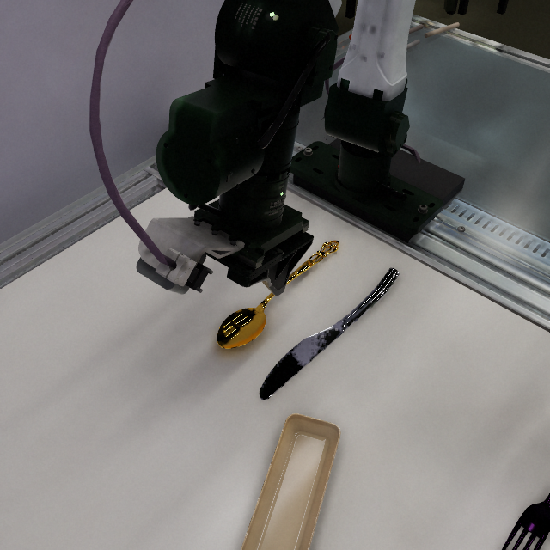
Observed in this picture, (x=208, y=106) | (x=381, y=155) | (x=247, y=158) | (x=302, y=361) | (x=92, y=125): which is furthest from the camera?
(x=381, y=155)

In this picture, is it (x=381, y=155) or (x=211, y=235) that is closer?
(x=211, y=235)

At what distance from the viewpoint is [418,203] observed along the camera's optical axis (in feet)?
2.54

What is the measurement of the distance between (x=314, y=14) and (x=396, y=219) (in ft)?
1.13

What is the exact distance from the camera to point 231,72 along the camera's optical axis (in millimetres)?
498

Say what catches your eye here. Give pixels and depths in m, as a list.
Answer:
- silver knife (299, 354): 0.643 m
- gold utensil (242, 326): 0.669 m
- beige utensil tray (296, 465): 0.558 m
- black fork (533, 524): 0.521 m

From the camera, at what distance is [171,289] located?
1.650 feet

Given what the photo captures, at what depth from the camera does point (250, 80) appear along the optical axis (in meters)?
0.49

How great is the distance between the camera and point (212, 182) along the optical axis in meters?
0.44

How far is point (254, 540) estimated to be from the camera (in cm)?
50.9

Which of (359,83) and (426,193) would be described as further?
(426,193)

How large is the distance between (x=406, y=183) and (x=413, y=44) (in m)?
0.42

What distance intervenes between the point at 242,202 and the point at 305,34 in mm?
143

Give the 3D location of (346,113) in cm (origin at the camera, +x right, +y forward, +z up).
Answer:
(7.8, 69.1, 17.5)

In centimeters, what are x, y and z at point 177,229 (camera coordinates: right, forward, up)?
(-7.8, 50.9, 3.6)

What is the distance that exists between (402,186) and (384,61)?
0.626 ft

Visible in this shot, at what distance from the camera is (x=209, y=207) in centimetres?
53.8

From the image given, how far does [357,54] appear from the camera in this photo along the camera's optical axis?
657 mm
